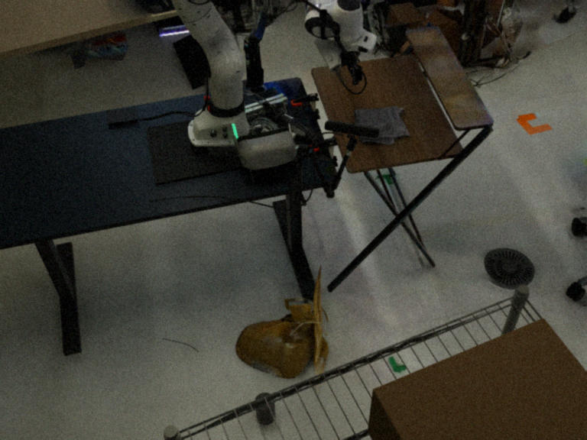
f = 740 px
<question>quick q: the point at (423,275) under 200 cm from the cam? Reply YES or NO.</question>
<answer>NO</answer>
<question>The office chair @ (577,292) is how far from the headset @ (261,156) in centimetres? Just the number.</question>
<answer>152</answer>
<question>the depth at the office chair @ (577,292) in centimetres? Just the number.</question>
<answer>310</answer>
